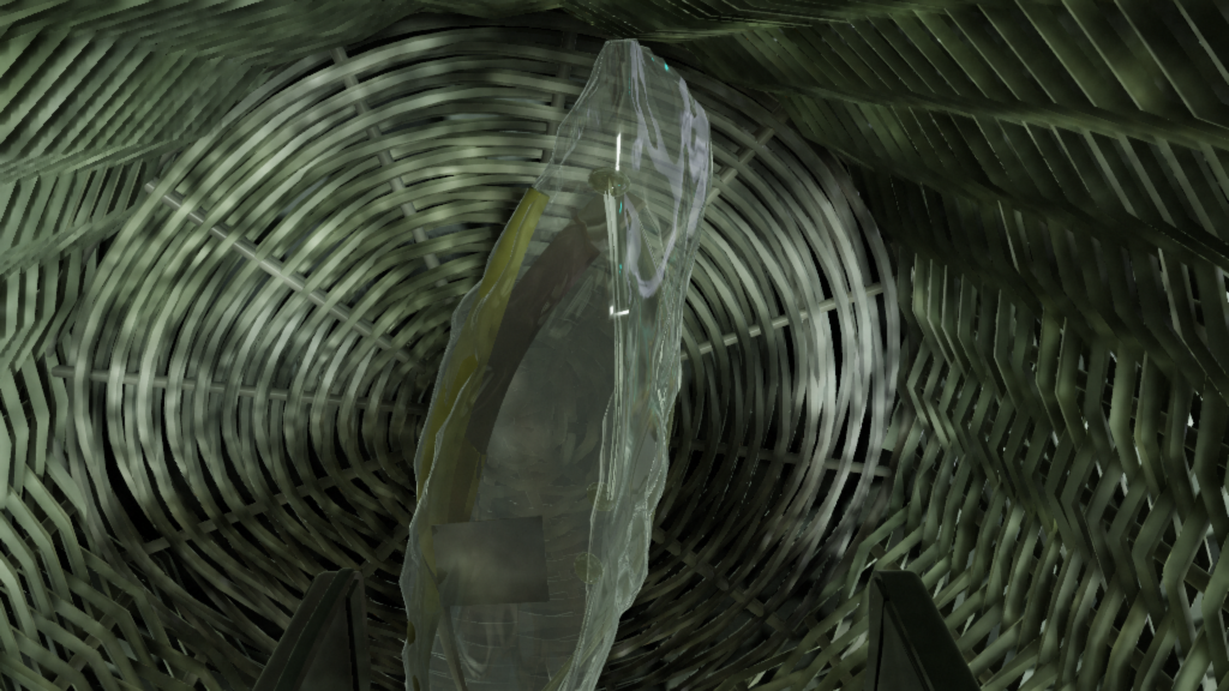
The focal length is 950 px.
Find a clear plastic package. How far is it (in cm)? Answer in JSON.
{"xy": [503, 497], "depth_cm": 17.3}
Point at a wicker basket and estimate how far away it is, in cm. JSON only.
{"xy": [975, 145], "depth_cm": 12.8}
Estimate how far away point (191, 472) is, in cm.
19.8
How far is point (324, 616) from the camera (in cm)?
12.4
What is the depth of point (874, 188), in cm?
19.0
